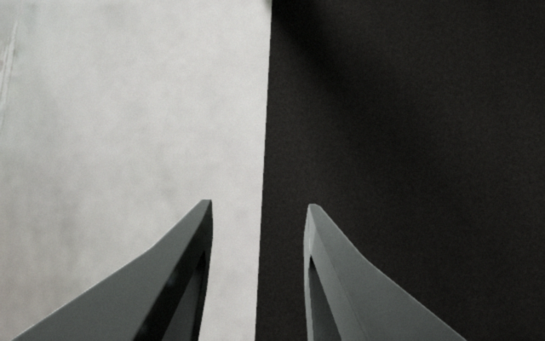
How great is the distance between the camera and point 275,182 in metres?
0.494

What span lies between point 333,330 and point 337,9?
0.494m

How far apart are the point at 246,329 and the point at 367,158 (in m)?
0.249

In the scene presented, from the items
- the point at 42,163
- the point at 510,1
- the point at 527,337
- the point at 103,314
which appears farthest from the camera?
the point at 42,163

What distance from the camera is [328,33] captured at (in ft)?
1.690

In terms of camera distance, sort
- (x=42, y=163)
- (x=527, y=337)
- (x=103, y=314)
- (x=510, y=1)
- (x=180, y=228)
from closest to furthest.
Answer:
(x=103, y=314) < (x=180, y=228) < (x=527, y=337) < (x=510, y=1) < (x=42, y=163)

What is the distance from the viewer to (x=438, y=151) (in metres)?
0.469

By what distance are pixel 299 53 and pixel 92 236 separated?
14.22 inches

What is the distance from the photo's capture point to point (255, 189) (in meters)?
0.496

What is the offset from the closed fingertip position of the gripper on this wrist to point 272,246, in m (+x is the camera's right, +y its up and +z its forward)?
(0.003, -0.079, 0.365)

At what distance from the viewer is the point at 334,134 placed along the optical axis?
0.492m

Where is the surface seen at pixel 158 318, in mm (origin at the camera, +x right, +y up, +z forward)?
(-18, -24, 64)

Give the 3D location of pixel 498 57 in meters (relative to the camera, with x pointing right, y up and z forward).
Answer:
(0.271, 0.135, 0.476)

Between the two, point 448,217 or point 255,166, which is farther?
point 255,166

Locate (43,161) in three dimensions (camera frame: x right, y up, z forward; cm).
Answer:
(-31.8, 1.2, 54.9)

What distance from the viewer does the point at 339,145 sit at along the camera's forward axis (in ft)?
1.604

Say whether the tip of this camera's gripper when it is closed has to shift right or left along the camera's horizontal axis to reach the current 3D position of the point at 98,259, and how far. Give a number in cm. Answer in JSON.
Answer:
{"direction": "left", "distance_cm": 22.1}

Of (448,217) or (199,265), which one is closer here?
(199,265)

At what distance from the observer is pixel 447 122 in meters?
0.473

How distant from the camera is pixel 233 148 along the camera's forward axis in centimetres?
50.9

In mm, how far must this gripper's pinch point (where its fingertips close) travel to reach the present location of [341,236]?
33

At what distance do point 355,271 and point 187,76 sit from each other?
1.645ft

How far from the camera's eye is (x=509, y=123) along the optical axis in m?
0.462

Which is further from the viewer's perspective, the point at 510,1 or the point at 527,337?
the point at 510,1

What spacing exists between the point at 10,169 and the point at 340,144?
45.6cm

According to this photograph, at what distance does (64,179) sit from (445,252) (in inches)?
19.47

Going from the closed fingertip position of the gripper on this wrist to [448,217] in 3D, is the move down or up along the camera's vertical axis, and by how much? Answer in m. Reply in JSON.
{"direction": "down", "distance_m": 0.040}
